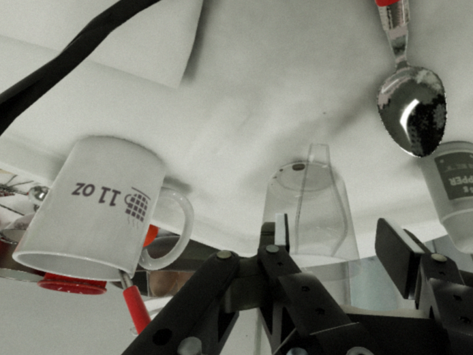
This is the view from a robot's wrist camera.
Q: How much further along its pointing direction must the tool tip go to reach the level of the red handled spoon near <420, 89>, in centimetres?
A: 3.0cm
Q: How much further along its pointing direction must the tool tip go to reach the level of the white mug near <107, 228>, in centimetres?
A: 3.3cm
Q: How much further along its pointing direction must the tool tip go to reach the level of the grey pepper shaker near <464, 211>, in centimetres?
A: 3.5cm
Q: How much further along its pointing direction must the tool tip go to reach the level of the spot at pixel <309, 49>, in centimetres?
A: 1.6cm
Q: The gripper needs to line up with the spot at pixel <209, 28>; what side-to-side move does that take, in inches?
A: 2.6in to the left
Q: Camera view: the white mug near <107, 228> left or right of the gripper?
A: Left
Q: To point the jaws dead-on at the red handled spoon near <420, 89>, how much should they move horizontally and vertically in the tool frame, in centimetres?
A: 5.7cm to the right; 7.8cm up
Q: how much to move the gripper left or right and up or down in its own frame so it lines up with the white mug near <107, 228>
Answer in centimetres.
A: 14.8cm to the left; 1.7cm down
